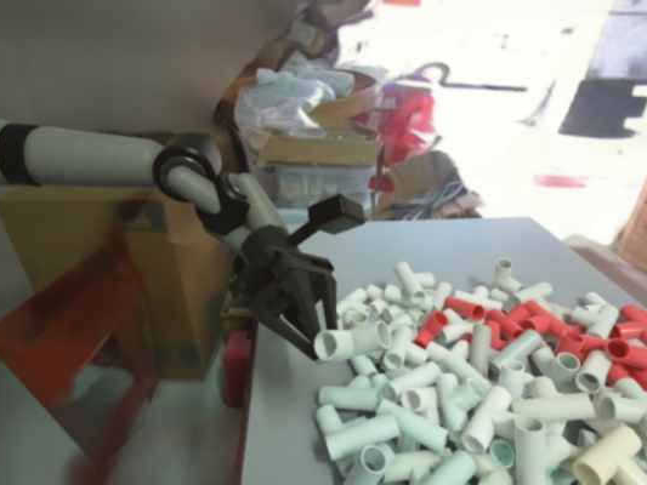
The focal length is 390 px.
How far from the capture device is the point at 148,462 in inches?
41.46

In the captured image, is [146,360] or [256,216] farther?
[146,360]

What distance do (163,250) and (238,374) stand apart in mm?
403

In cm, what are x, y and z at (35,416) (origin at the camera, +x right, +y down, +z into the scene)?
(-85.7, 51.9, 118.8)

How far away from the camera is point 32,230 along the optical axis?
3.387 feet

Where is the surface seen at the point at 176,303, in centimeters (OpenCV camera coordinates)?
(-42.6, 17.8, 114.5)

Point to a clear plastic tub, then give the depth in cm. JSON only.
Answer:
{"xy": [306, 175], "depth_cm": 127.6}

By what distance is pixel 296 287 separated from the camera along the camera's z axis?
35.7cm

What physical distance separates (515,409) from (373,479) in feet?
0.556

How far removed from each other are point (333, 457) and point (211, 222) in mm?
268

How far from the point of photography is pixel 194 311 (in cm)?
121.0

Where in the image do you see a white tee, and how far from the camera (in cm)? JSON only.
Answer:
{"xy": [380, 335], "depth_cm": 34.1}

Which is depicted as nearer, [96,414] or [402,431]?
[402,431]

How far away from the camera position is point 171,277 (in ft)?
3.607

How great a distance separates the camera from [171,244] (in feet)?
3.440

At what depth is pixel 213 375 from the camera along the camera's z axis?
1.310 m

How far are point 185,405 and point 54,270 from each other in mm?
540

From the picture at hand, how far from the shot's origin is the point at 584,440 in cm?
40.2

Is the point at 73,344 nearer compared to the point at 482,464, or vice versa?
the point at 482,464
